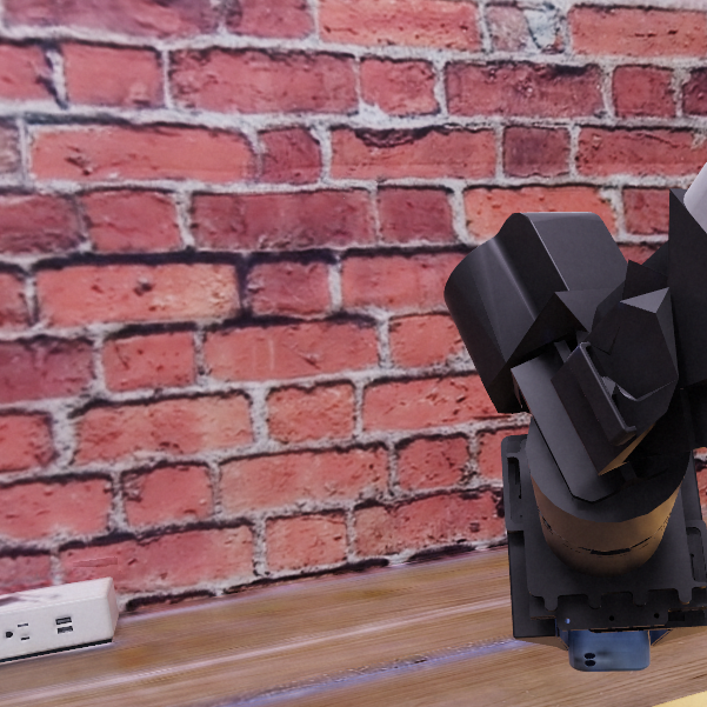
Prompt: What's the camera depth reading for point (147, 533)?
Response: 0.883 metres

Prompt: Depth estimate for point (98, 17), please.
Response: 0.906 metres

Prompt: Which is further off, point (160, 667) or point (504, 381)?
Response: point (160, 667)

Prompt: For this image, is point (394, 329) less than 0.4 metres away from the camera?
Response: no

